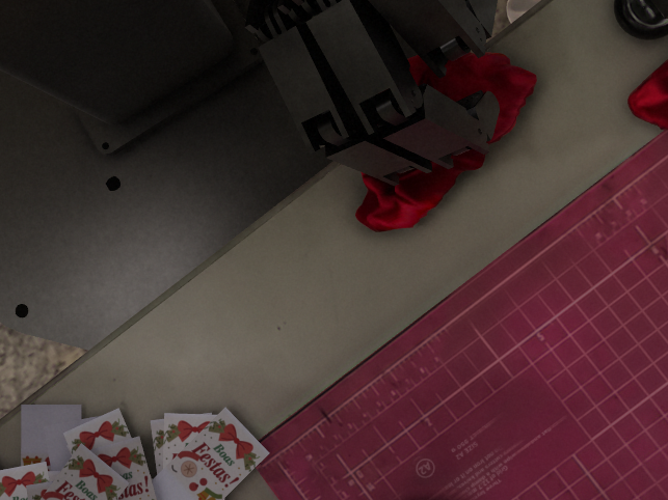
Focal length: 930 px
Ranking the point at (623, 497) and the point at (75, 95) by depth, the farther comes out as the point at (75, 95).
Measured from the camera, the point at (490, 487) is four hundred ninety-six millimetres away.
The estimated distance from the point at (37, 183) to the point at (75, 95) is one hundred sixty-two millimetres.
